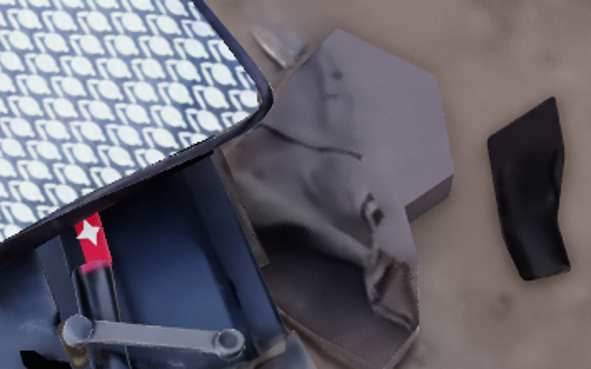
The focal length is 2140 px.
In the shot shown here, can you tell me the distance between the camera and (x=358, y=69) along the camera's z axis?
1.894m

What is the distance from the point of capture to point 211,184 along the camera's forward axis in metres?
1.678

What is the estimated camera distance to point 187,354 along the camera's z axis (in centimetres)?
158.2

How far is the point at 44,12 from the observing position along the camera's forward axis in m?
1.599

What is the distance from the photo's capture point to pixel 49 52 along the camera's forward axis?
5.211 ft

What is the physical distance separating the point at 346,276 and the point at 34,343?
1.104 ft

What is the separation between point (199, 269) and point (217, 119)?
123 mm

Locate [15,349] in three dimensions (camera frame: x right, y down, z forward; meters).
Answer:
(-0.205, 0.121, 1.567)

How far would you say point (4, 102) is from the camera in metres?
1.571

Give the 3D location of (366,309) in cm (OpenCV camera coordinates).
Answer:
(5.9, 10.4, 179.4)

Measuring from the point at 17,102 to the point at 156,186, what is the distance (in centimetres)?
14.1

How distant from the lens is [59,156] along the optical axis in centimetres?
155.4

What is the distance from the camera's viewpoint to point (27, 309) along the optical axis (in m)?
1.579

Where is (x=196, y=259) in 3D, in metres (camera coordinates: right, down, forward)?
(-0.075, 0.057, 1.626)

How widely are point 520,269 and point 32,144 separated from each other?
486mm

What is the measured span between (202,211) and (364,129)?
0.257 m

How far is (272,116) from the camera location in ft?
6.187
